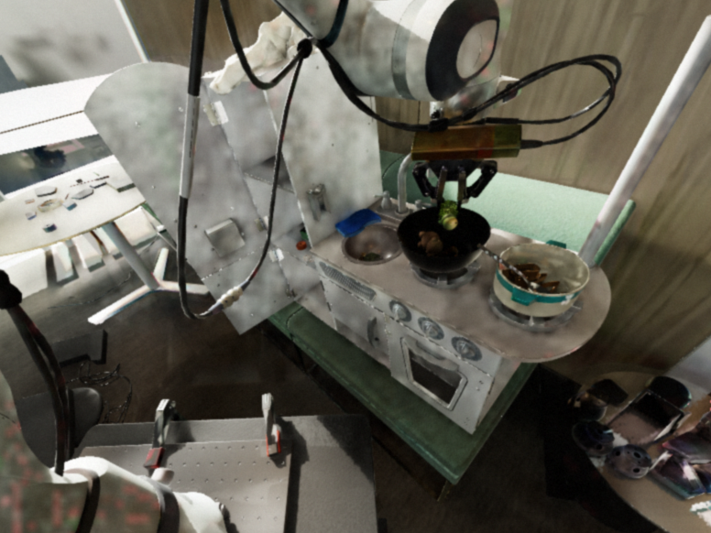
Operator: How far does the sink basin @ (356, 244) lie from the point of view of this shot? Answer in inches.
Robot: Approximately 32.0 in.
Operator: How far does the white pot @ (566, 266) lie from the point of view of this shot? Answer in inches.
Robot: Approximately 20.9 in.
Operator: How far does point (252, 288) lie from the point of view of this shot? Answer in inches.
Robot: Approximately 40.3 in.
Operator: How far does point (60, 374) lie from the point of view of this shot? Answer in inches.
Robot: Approximately 7.8 in.
